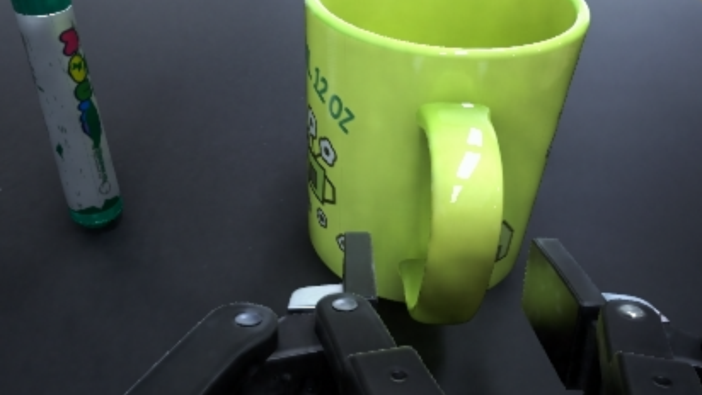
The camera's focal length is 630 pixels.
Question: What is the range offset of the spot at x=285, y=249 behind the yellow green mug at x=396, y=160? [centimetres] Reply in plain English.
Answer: With the yellow green mug at x=396, y=160 set to zero depth, the spot at x=285, y=249 sits at 5.7 cm.

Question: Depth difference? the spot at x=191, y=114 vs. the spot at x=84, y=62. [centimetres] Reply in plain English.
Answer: The difference in camera distance, the spot at x=191, y=114 minus the spot at x=84, y=62, is 10.6 cm.

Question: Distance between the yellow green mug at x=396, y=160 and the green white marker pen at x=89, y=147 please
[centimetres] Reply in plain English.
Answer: Between the yellow green mug at x=396, y=160 and the green white marker pen at x=89, y=147, the distance is 11.2 cm.

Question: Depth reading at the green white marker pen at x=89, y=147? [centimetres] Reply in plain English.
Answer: The distance between the lens and the green white marker pen at x=89, y=147 is 22.2 cm.

